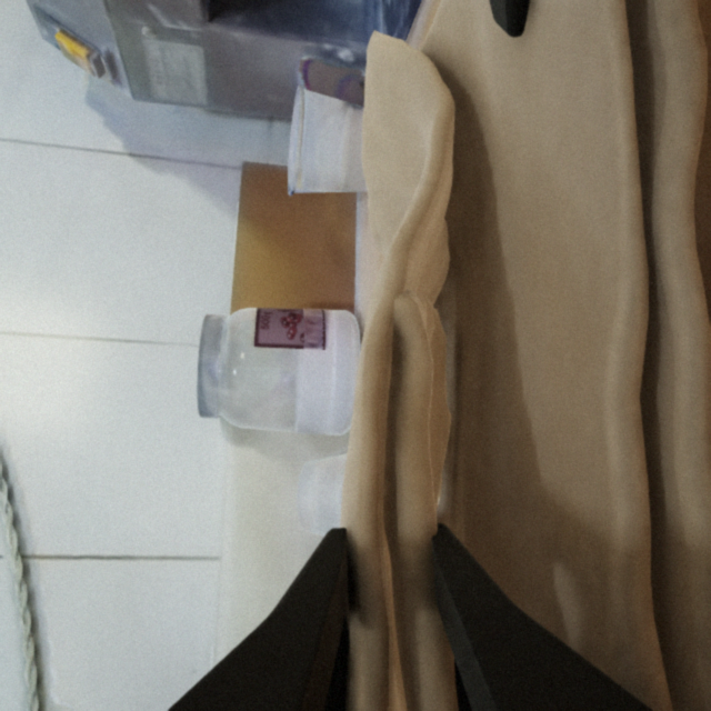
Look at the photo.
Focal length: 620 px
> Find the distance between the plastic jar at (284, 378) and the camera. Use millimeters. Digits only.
633
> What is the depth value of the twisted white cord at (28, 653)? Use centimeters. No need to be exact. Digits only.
65
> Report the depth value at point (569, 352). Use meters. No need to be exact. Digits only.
0.12
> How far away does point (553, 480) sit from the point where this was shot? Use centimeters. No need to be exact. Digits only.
12
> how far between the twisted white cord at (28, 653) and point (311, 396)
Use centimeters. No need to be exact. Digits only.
40
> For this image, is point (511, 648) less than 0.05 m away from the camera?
No
